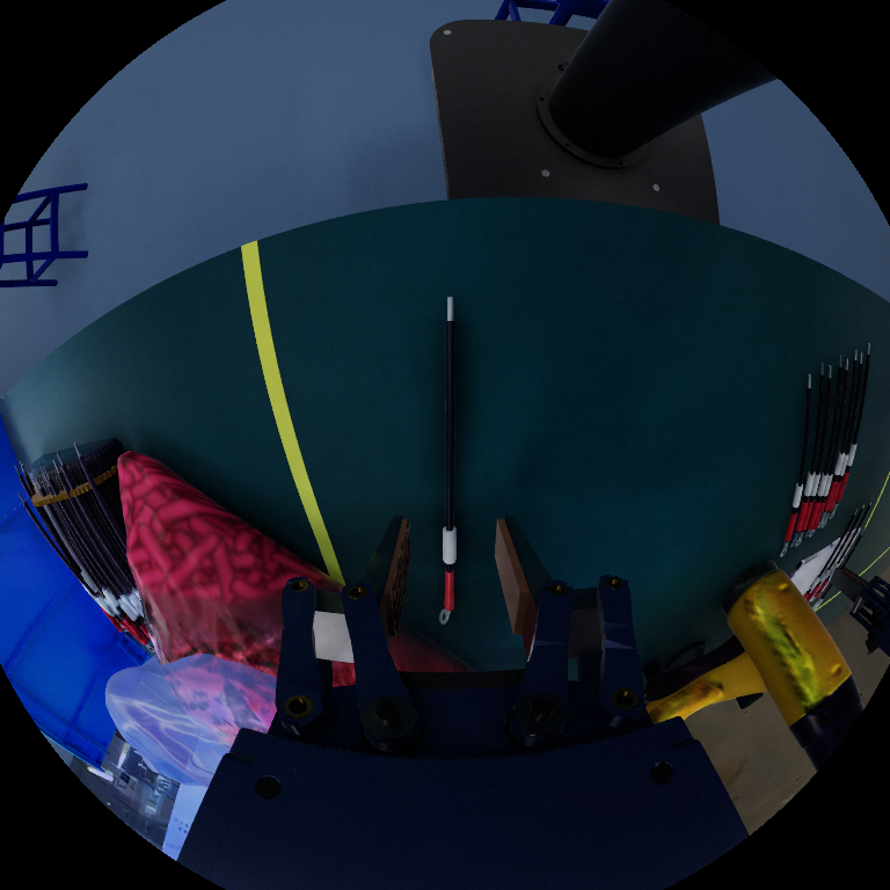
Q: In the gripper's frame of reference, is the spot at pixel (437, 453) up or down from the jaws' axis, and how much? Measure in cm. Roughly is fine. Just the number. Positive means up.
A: 3
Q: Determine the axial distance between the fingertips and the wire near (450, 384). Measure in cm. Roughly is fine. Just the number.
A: 1
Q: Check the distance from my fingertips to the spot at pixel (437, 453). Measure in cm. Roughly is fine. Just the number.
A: 4
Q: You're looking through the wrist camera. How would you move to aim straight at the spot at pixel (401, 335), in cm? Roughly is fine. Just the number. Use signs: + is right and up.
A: -2, 9
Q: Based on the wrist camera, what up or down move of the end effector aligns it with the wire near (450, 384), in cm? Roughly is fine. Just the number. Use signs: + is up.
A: 7
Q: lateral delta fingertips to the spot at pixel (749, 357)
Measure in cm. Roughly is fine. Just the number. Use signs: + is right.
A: 18
